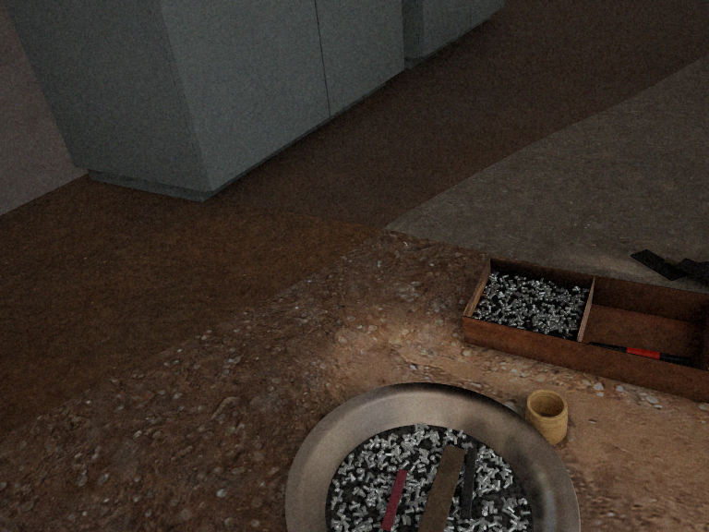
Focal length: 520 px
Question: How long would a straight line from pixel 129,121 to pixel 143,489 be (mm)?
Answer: About 780 millimeters

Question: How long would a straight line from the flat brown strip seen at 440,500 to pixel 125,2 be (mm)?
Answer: About 913 millimeters

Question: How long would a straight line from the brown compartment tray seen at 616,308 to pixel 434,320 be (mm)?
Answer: About 229 millimeters

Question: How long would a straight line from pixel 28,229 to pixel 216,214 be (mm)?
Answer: About 408 millimeters

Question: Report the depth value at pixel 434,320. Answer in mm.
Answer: About 719 millimeters

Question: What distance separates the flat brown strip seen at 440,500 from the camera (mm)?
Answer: About 480 millimeters

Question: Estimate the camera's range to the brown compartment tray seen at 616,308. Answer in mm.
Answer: About 661 millimeters

